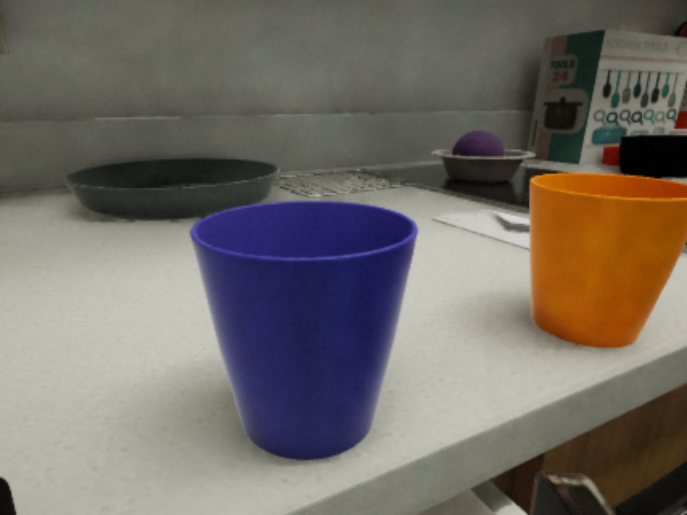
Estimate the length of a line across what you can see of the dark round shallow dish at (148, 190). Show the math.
True span ≈ 21.4 cm
Opposite edges: (74, 193), (273, 185)
Apparent span = √((273 - 74)² + (193 - 185)²) = 199 px
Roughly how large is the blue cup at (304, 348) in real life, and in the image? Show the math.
True span ≈ 9.9 cm
Opposite edges: (304, 201), (304, 460)
Apparent span = 460 - 201 = 259 px
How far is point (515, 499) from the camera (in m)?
0.26
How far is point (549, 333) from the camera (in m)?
0.24
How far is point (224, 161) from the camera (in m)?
0.68
